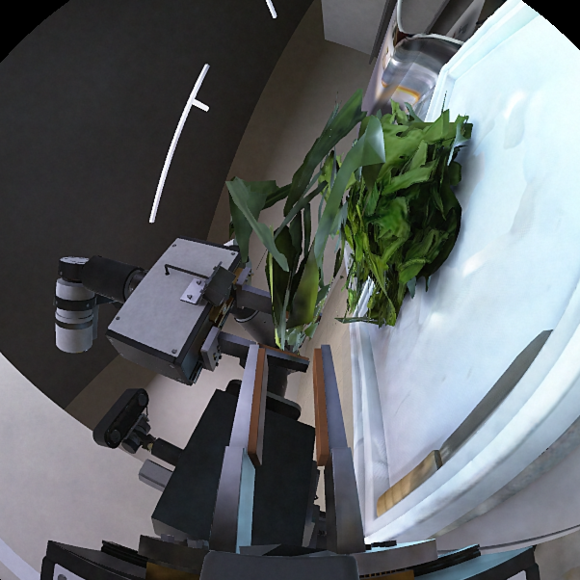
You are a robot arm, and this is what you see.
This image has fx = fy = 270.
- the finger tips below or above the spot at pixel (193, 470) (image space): Above.
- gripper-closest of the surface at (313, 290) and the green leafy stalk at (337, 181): The surface at (313, 290).
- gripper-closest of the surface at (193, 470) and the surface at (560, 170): The surface at (560, 170).
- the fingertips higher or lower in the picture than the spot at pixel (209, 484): Higher.
